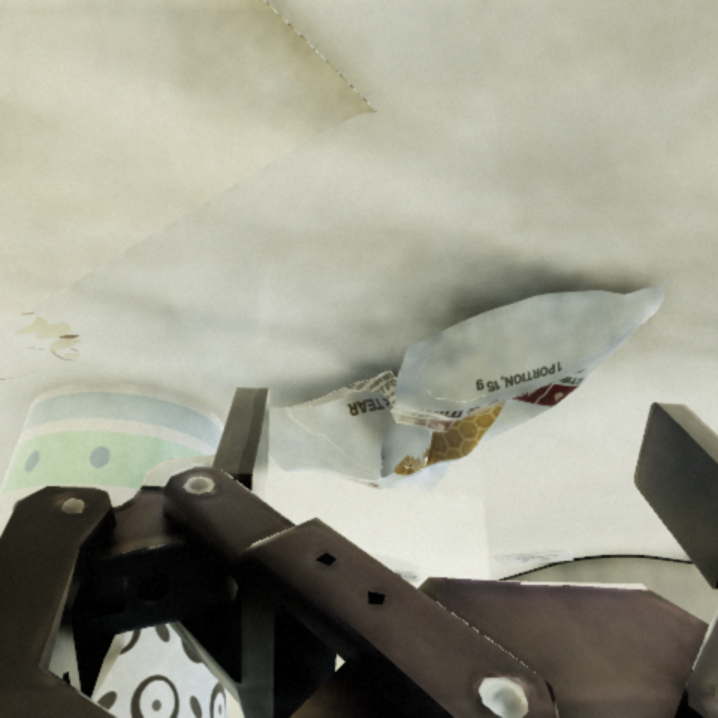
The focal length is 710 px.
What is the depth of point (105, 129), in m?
0.116
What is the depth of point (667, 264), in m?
0.148
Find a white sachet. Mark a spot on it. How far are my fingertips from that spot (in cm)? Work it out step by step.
Where the fingertips would meet: at (447, 410), depth: about 17.2 cm
White sachet: at (473, 385), depth: about 14.3 cm
Forward = object depth - fingertip depth = 14.3 - 17.2 = -2.9 cm
Right of the fingertips: about 0.1 cm
Down from the fingertips: about -0.7 cm
Straight-line distance = sqrt(forward^2 + right^2 + down^2) = sqrt((-2.9)^2 + 0.1^2 + (-0.7)^2) = 3.0 cm
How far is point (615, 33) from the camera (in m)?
0.100
